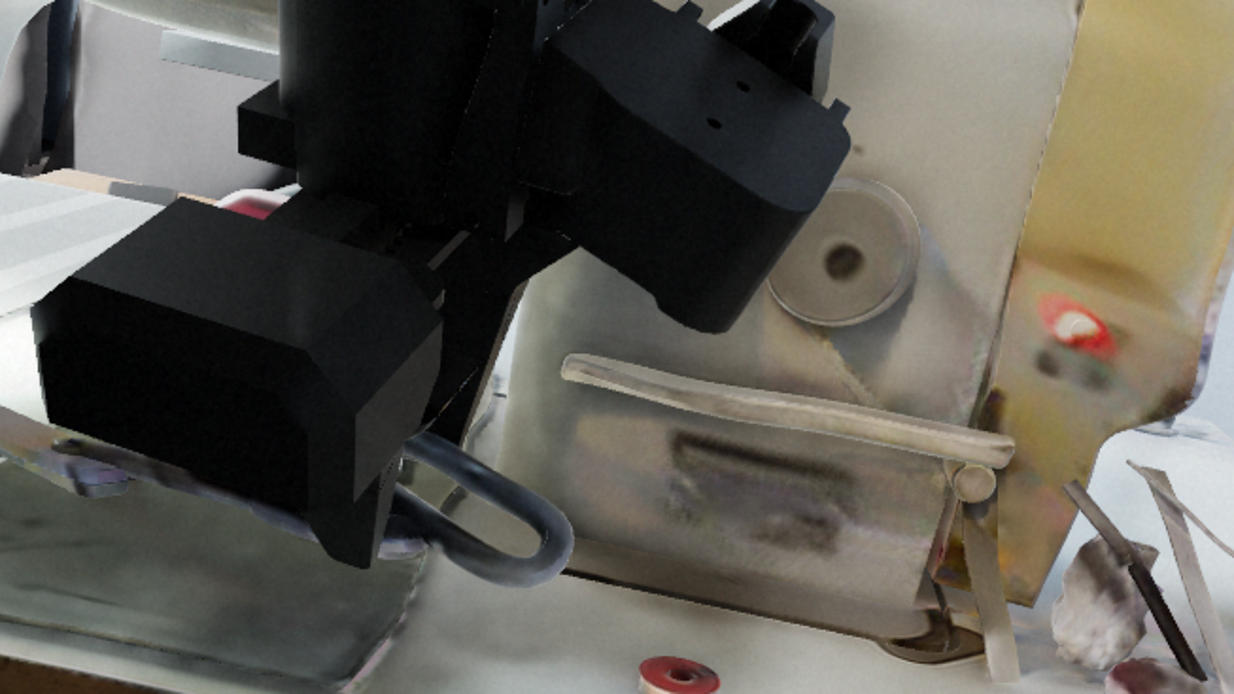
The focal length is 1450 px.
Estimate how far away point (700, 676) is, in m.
0.360
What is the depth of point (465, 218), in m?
0.273
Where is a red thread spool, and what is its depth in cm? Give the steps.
Location: (694, 681)
Endpoints: (638, 687), (719, 687)
Apparent size = 719 - 638 = 81 px
True size ≈ 2.0 cm
Depth = focal length * true size / apparent size = 1450 * 2.0 / 81 = 35.8 cm
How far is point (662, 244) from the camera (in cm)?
26.6
